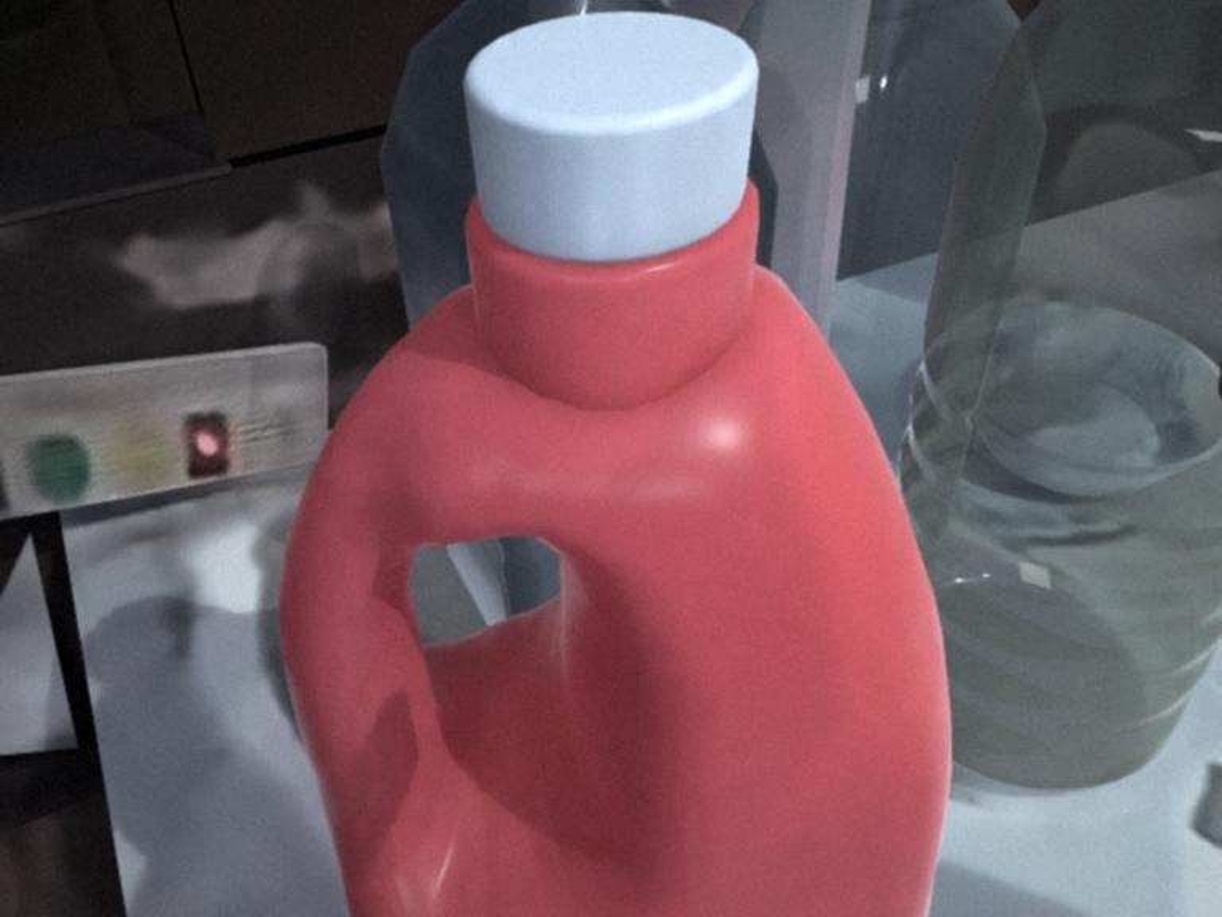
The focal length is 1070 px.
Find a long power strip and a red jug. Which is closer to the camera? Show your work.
Long power strip: pixel (158, 409), depth ≈ 41.5 cm
Red jug: pixel (820, 758), depth ≈ 16.7 cm
Compare the depths: 16.7 < 41.5
Answer: red jug
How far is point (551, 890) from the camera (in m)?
0.198
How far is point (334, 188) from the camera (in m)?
0.434
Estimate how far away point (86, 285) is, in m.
0.410
